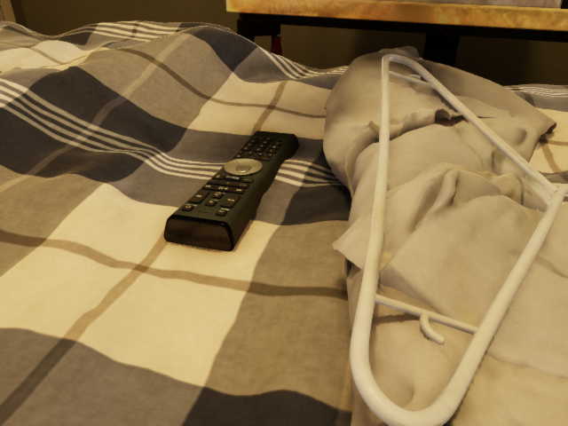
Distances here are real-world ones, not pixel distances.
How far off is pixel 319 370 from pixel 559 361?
0.344ft

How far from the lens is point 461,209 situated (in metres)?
0.257

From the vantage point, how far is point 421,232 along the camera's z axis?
0.771 ft

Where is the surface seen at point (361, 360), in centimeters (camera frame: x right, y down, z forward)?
(2.9, 5.5, 17.2)

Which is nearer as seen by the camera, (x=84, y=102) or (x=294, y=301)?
(x=294, y=301)

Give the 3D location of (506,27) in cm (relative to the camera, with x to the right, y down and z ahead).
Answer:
(32.8, -27.3, 68.2)

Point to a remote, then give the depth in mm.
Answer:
(209,211), 335 mm

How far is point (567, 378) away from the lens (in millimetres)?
179

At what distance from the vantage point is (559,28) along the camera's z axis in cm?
65.9

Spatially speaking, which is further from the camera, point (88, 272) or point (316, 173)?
point (316, 173)

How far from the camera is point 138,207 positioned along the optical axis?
0.376 m

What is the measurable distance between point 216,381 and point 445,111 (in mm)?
267

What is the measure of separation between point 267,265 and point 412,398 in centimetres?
14.7

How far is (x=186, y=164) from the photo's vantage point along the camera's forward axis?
1.502 ft

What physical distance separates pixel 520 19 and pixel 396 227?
1.895 ft

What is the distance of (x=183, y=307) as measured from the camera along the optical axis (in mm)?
280

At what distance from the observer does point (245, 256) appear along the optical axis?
31.8 centimetres

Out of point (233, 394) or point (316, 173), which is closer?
point (233, 394)

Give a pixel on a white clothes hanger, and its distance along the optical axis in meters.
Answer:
(390, 415), 0.159 meters
